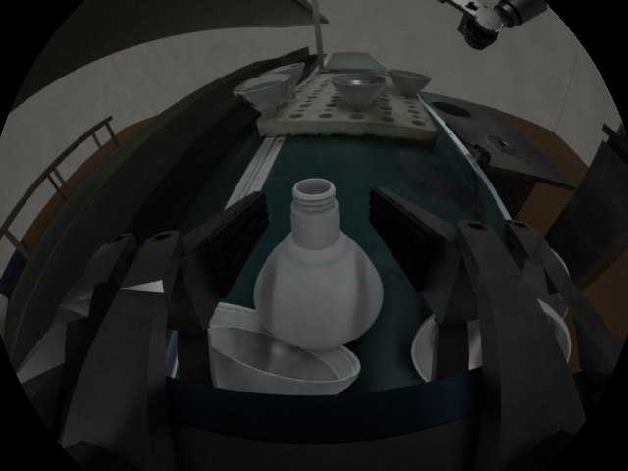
- What distance is the white lamp housing located at (354, 87) from the camera at?
- around 36.1 centimeters
- The point at (250, 360) closer than 20 centimeters to the lens?
- yes
- depth from camera for the point at (392, 85)
- around 57.4 centimeters
- what is distance of the point at (304, 123) to the camera
- around 40.0 centimeters
- i need the depth for the point at (338, 449)
- around 1.2 centimeters
